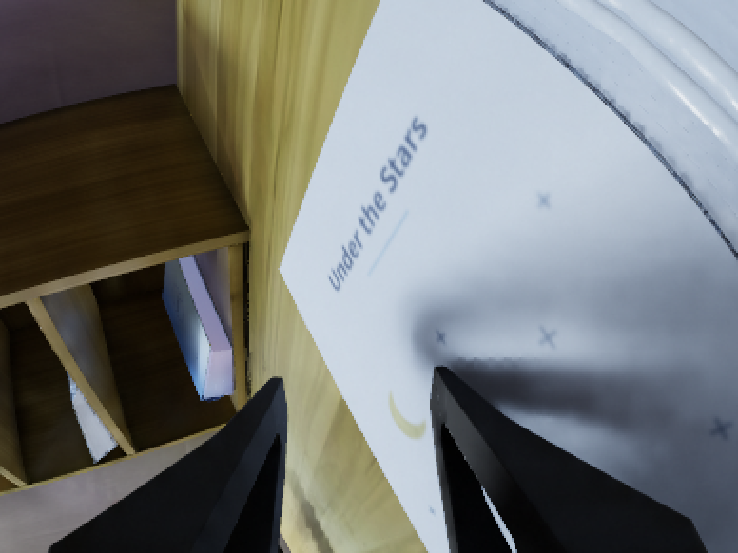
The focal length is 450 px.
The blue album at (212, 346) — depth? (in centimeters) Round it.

around 40 cm

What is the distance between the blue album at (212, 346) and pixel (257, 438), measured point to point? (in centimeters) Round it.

around 34 cm

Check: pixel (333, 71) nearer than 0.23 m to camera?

yes

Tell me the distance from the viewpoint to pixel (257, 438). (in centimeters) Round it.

around 8 cm

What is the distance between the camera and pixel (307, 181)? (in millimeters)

around 211 mm

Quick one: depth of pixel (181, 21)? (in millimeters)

around 362 mm

